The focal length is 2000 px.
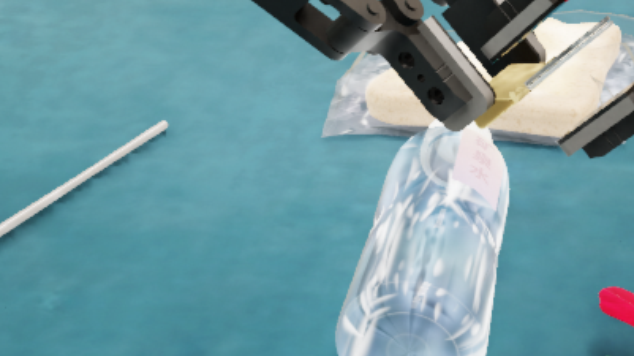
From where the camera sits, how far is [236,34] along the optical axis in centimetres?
108.2

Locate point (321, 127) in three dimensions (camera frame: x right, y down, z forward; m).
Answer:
(0.002, -0.025, 0.979)

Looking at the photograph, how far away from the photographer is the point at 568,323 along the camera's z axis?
813 mm

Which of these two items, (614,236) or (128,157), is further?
(128,157)

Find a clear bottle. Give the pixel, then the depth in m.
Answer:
[440,337], 0.739 m

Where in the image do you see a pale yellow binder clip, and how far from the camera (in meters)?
(530, 76), 0.706 meters

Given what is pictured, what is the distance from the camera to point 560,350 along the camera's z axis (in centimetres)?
79.6

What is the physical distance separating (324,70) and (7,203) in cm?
19.7

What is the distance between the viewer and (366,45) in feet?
2.25

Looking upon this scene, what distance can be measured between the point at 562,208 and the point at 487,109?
0.648 ft

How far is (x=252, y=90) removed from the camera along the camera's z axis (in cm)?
101.9

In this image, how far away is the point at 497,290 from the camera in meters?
0.84

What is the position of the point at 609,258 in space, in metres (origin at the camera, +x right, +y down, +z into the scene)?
(0.125, 0.034, 0.857)

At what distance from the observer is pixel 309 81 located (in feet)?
3.36

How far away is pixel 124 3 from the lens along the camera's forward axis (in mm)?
1126

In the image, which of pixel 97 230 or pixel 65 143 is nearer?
pixel 97 230

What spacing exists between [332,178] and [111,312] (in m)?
0.14

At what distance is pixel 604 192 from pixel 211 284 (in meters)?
0.19
